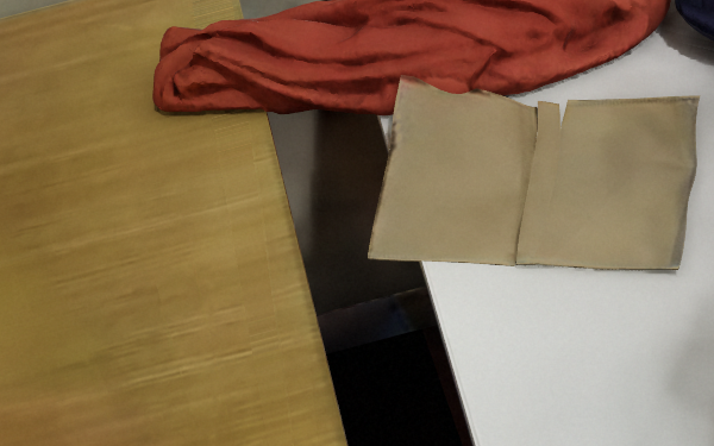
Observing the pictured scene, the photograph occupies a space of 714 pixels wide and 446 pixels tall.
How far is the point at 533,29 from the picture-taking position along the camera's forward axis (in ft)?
2.492

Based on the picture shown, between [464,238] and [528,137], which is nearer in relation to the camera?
[464,238]

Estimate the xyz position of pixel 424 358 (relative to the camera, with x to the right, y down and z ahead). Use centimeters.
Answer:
(10.7, 21.5, 148.7)

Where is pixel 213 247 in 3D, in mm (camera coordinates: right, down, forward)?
(-109, 19, 709)

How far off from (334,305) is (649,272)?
84.8 centimetres

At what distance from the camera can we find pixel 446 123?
2.428 ft

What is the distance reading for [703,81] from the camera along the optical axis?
0.759 m

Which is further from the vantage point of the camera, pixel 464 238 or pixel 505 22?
pixel 505 22

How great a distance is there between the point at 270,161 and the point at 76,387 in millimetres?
243

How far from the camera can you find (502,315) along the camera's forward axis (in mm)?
628

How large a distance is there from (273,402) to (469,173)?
9.26 inches

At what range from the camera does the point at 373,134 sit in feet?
4.018

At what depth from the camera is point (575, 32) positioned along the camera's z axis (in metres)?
0.780

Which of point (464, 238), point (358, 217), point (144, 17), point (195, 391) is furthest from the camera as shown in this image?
point (358, 217)

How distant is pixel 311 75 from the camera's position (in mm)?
774

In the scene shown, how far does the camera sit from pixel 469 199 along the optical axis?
2.290 feet

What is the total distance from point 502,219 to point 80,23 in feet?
1.718

